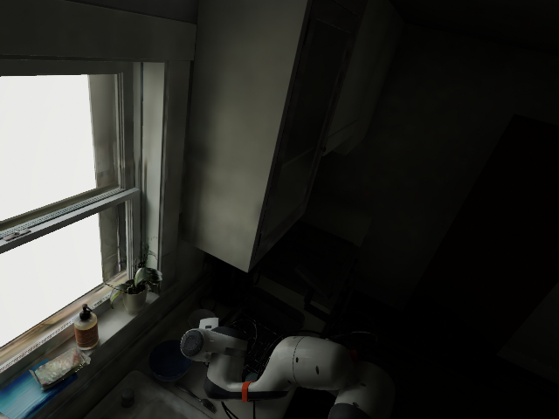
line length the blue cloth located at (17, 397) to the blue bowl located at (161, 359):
518 mm.
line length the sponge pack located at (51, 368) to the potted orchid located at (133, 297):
296 mm.
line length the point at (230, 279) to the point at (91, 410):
719 mm.
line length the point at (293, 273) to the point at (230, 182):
1053 mm.
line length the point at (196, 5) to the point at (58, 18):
429 mm.
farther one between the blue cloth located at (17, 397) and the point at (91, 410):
The point at (91, 410).
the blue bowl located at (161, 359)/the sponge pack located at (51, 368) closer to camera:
The sponge pack.
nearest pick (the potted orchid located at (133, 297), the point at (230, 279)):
The potted orchid located at (133, 297).
